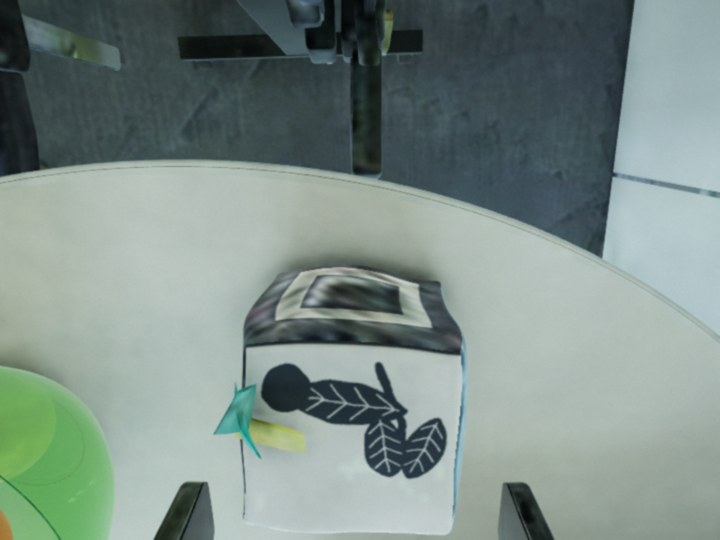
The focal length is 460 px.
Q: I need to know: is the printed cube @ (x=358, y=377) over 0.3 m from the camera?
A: No
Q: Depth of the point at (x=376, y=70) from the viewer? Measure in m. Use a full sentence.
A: From the look of it, the point at (x=376, y=70) is 0.259 m from the camera.
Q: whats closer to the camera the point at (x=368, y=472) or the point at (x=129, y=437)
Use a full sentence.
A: Depth-wise, of the point at (x=368, y=472) and the point at (x=129, y=437), the nearer is the point at (x=368, y=472).
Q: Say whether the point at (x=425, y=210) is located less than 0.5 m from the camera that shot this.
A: Yes
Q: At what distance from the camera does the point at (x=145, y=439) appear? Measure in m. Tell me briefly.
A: The scene depth at the point at (x=145, y=439) is 0.255 m.
